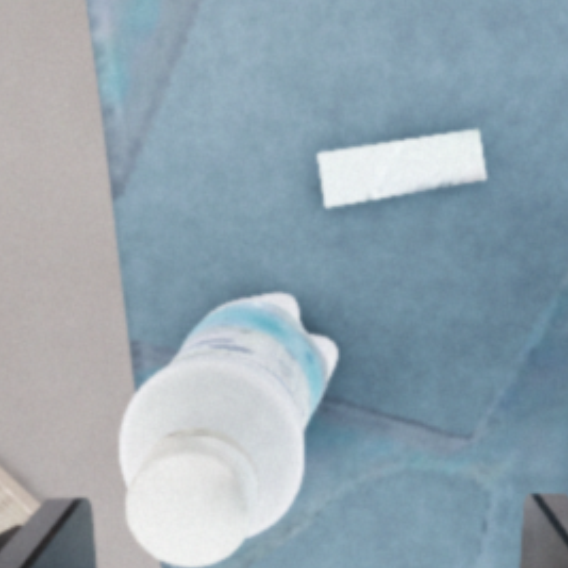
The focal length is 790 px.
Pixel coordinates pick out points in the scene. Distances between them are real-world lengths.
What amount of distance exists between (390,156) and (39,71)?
850mm

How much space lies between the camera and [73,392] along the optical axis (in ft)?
3.685

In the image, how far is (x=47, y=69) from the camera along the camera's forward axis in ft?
3.504

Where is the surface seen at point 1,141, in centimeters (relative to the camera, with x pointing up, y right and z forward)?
(17.6, -36.1, 108.3)

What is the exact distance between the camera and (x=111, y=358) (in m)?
1.114

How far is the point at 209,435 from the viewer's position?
197mm

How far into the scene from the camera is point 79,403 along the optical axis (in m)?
1.125

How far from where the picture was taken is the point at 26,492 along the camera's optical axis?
111.8 centimetres

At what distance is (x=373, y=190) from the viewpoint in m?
0.325

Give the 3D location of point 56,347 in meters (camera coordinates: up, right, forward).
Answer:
(-0.094, -0.311, 1.116)

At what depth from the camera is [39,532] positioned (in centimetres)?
12.7

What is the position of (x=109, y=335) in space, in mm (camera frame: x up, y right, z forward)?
(-76, -237, 1110)

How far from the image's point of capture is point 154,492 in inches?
7.34
